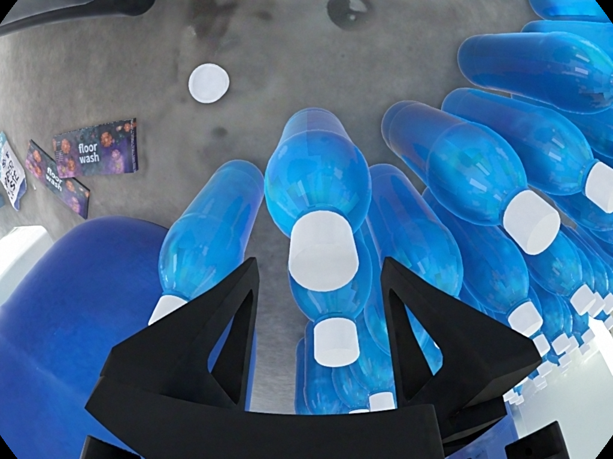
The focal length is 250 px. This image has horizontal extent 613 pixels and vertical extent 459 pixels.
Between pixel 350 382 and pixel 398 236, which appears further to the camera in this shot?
pixel 350 382

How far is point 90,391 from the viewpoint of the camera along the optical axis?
14.9 cm

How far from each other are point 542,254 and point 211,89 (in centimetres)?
47.5

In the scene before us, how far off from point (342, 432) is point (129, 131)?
430mm

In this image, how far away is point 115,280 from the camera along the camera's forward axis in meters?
0.257

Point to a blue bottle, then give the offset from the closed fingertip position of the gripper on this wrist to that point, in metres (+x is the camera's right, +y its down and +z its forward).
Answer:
(446, 140), offset (0.095, -0.082, 0.042)

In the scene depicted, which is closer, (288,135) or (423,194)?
(288,135)

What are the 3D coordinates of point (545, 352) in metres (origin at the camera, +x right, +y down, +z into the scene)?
(0.326, 0.168, 0.207)

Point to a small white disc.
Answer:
[208, 83]

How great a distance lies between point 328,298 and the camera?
0.178 metres

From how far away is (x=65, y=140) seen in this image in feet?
0.972

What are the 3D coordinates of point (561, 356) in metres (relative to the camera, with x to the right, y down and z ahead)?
(0.599, 0.299, 0.325)

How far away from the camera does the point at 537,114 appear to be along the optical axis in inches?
5.26

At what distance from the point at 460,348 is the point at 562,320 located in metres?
0.456

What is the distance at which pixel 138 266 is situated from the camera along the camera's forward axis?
29.2 centimetres

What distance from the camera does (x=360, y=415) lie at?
3.4 centimetres

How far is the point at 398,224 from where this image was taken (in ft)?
0.719

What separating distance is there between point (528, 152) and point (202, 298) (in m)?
0.241

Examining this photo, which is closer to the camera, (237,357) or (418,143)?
(237,357)
